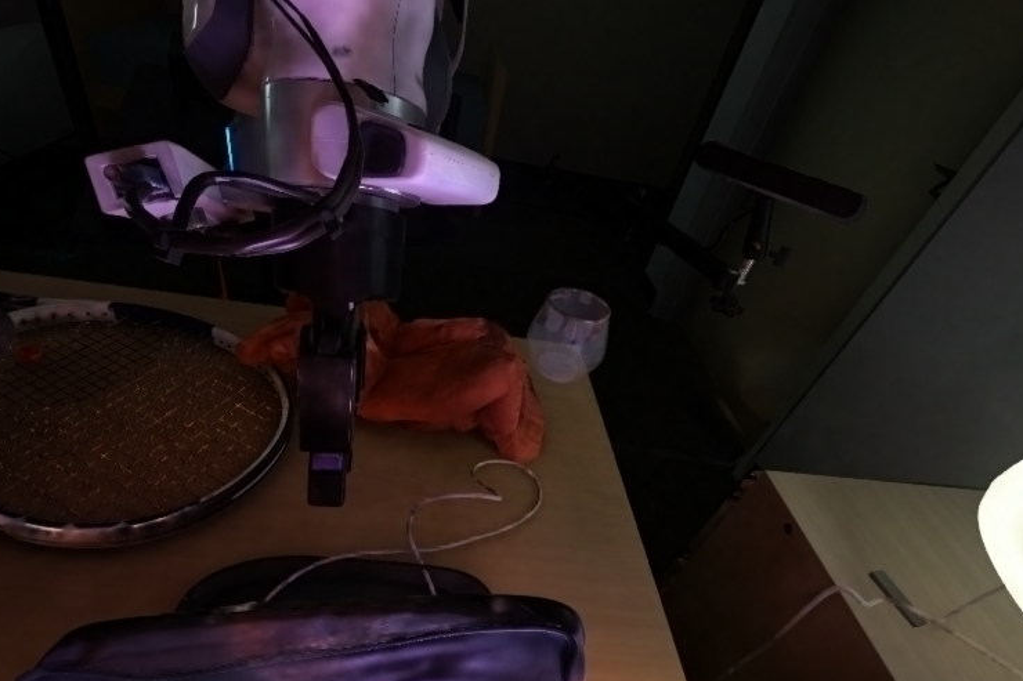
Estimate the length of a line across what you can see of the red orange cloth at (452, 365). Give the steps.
True size ≈ 12.6 cm
Endpoints: (434, 430), (467, 317)
Size in pixels = √((467 - 434)² + (430 - 317)²) = 118 px
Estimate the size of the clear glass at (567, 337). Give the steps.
True size ≈ 12.2 cm
Endpoints: (553, 382), (583, 290)
Size in pixels = √((583 - 553)² + (382 - 290)²) = 97 px
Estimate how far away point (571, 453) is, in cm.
56.0
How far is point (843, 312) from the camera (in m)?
1.51
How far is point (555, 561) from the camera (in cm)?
45.5
